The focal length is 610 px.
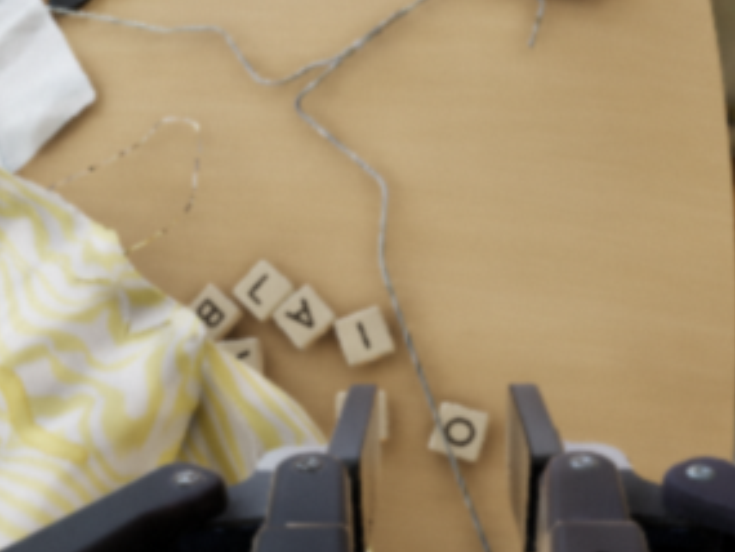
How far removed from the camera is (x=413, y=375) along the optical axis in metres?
0.231

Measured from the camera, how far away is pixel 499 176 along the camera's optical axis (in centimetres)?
25.0

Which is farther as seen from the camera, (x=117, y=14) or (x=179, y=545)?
(x=117, y=14)

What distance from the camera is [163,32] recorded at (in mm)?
291

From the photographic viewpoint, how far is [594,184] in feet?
0.803

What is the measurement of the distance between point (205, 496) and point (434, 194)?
0.187 meters

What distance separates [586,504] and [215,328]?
187 mm

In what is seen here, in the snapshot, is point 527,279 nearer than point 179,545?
No

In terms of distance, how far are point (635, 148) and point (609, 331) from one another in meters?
0.085

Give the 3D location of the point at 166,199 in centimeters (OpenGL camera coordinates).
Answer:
(-9.1, 3.4, -26.3)

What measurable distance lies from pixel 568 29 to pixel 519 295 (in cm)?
13.7

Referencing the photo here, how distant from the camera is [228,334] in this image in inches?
9.57

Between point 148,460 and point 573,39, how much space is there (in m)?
0.254

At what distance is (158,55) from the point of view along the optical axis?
28.7 centimetres

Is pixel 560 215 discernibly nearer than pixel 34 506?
No

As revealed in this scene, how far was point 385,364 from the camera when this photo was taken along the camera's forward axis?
0.233m

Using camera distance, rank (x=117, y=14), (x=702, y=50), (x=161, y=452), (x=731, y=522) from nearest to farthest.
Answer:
1. (x=731, y=522)
2. (x=161, y=452)
3. (x=702, y=50)
4. (x=117, y=14)

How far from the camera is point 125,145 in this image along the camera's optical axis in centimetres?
27.4

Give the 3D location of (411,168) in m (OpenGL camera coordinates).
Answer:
(0.018, 0.045, -0.255)

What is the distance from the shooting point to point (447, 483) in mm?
219

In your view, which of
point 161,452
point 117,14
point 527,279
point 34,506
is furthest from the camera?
point 117,14

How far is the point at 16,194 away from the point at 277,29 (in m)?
0.146

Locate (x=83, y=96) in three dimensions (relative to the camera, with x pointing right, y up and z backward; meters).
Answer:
(-0.146, 0.090, -0.280)
